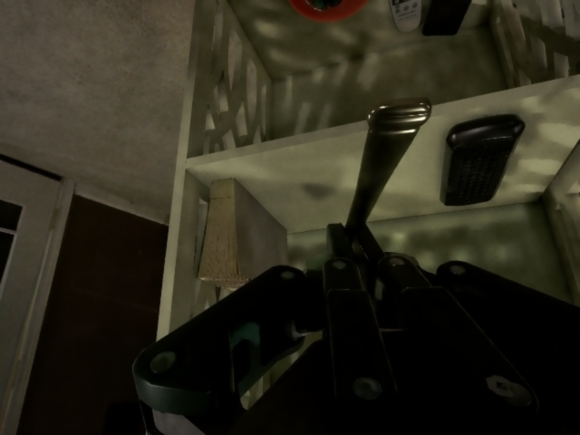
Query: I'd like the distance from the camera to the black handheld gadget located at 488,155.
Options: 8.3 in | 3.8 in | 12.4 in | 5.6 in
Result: 12.4 in
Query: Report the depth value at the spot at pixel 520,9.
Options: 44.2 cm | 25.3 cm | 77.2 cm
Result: 44.2 cm
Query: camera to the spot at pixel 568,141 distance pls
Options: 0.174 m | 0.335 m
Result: 0.335 m
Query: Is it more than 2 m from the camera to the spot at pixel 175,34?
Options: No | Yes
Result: No
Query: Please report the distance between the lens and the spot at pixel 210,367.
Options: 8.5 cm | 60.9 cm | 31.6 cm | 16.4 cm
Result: 8.5 cm
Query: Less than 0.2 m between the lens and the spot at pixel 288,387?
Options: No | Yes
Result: Yes
